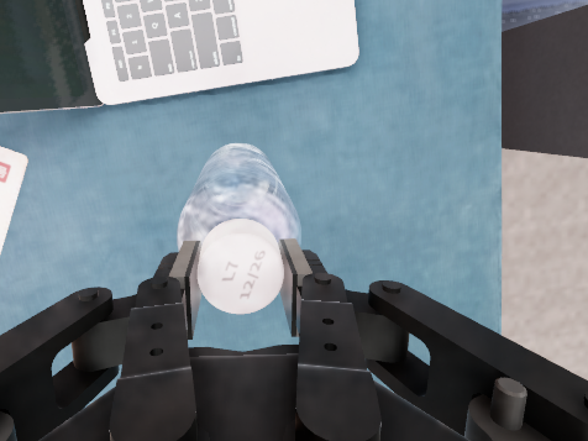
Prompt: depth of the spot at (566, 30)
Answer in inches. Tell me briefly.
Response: The spot at (566, 30) is at a depth of 15.6 in.

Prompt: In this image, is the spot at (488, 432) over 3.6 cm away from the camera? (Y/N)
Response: Y

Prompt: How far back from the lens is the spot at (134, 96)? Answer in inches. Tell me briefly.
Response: The distance between the lens and the spot at (134, 96) is 11.1 in.

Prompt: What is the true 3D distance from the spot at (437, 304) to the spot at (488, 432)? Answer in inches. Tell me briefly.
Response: The real-world distance between the spot at (437, 304) and the spot at (488, 432) is approximately 1.3 in.

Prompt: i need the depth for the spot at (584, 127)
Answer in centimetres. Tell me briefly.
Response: The spot at (584, 127) is at a depth of 38.7 cm.

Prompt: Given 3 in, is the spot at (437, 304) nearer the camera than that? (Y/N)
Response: N

